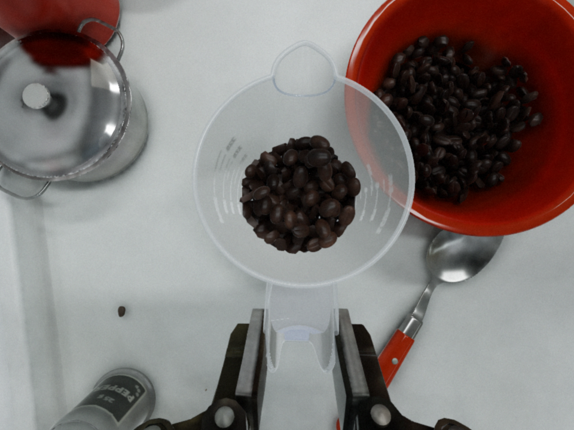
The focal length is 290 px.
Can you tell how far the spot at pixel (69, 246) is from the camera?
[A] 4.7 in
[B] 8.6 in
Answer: [B] 8.6 in
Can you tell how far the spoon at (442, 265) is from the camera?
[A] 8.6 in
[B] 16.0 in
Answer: [A] 8.6 in
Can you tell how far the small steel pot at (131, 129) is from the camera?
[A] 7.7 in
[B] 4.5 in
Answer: [A] 7.7 in
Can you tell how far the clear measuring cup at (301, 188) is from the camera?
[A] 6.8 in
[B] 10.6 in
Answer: [A] 6.8 in
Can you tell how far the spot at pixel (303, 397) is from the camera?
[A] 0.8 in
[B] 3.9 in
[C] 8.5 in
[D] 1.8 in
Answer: [C] 8.5 in
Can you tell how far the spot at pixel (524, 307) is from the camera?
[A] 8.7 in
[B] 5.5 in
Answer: [A] 8.7 in
